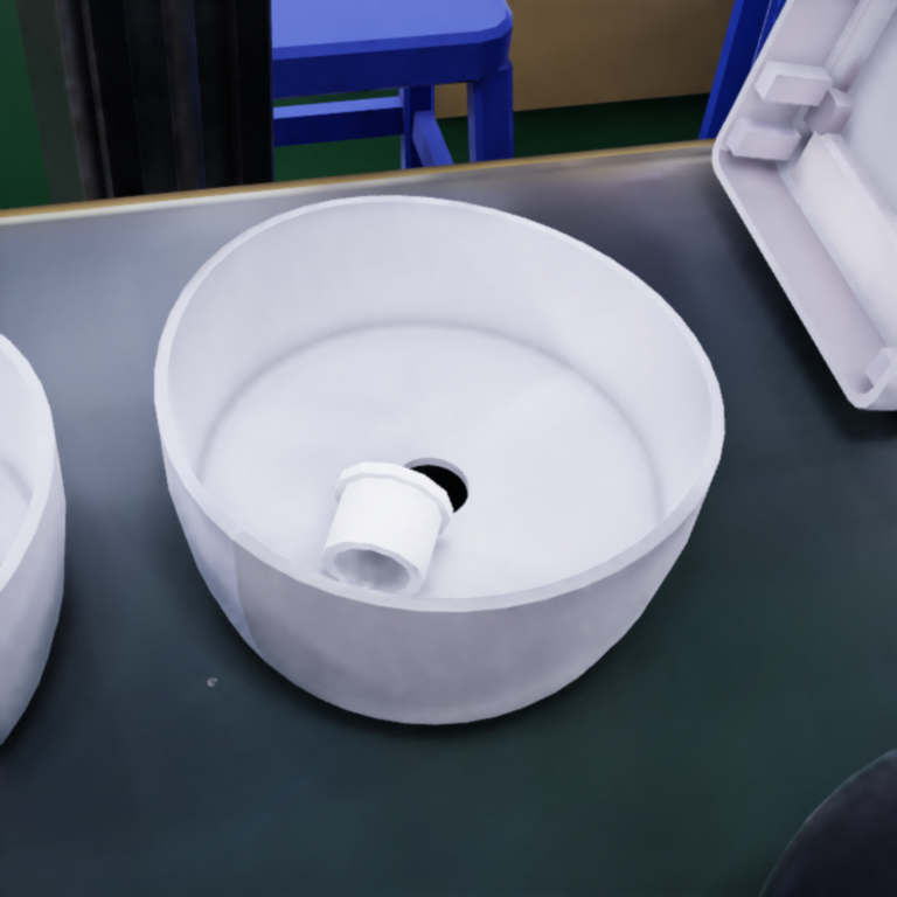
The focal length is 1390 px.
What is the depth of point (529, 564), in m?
0.284
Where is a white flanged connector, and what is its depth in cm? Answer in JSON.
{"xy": [389, 528], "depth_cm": 26.2}
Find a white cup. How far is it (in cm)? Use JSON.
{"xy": [515, 412], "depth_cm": 31.1}
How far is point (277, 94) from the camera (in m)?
1.031
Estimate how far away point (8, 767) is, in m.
0.267
